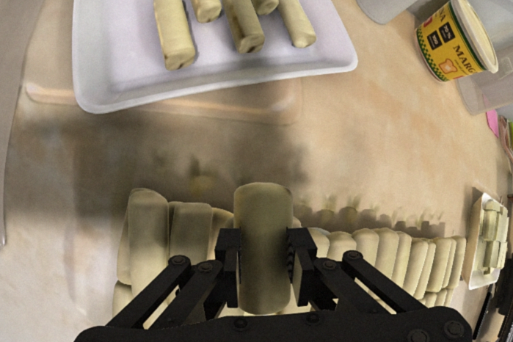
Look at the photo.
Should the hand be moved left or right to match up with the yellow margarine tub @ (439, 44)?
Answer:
right
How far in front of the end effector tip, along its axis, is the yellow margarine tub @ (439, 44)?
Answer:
0.193m
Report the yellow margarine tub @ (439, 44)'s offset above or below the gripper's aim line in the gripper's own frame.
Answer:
up by 0.154m
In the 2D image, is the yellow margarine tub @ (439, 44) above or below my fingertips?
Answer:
above
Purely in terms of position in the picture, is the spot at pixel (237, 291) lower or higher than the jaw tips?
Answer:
lower
